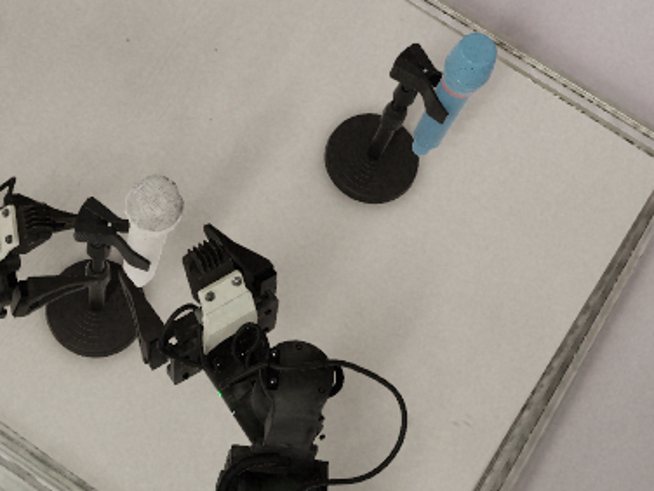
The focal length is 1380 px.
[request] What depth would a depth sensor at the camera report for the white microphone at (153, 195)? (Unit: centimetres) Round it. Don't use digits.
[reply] One hundred thirteen centimetres
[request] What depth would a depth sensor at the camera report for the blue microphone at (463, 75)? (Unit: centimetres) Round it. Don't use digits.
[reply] One hundred thirty-one centimetres
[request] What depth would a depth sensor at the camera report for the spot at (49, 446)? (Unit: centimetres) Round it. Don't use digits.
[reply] One hundred forty-five centimetres
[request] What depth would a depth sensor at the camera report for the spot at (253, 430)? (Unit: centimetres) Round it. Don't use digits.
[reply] One hundred eleven centimetres
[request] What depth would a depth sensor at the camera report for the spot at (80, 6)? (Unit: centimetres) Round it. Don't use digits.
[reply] One hundred sixty-two centimetres
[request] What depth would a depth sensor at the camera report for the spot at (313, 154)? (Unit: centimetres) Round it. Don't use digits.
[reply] One hundred sixty-one centimetres
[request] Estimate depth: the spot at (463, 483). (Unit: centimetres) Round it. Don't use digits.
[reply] One hundred fifty-one centimetres
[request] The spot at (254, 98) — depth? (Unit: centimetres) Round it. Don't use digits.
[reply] One hundred sixty-two centimetres
